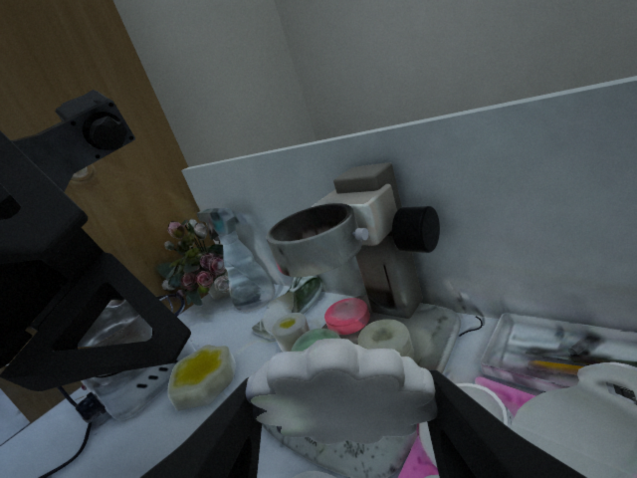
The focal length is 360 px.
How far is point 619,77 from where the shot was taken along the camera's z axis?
2.853 ft

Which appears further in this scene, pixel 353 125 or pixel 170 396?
pixel 353 125

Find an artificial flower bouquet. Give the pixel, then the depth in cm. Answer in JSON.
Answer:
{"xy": [190, 271], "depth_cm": 61.4}

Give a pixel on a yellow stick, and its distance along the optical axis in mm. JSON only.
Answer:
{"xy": [539, 366], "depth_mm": 352}

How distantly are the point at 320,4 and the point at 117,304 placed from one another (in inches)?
45.83

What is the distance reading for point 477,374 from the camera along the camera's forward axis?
0.376m

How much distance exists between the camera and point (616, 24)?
83.0 cm

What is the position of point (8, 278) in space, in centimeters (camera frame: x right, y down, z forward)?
(-14.6, 1.9, 16.8)

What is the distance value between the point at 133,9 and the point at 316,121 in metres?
0.717

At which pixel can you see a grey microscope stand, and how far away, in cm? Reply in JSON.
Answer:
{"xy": [384, 263], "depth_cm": 42.9}

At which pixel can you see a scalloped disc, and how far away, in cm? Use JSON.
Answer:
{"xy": [296, 400], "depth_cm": 8.5}

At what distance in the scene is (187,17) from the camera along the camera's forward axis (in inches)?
41.58

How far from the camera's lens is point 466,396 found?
8.1cm

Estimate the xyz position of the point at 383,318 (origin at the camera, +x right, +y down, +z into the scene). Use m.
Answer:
(0.085, 0.104, 0.468)

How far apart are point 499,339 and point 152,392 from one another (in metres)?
0.457

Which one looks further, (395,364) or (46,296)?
(46,296)

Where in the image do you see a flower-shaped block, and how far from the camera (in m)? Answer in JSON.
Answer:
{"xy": [193, 372], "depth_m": 0.479}

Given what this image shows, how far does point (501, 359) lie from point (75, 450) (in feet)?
1.736

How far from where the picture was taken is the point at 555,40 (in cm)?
90.5

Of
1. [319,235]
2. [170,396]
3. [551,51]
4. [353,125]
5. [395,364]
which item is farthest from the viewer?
[353,125]

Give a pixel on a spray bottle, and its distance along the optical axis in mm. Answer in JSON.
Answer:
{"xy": [243, 290], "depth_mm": 615}

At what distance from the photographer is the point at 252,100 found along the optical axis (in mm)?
1245

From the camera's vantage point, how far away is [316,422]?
0.309 feet
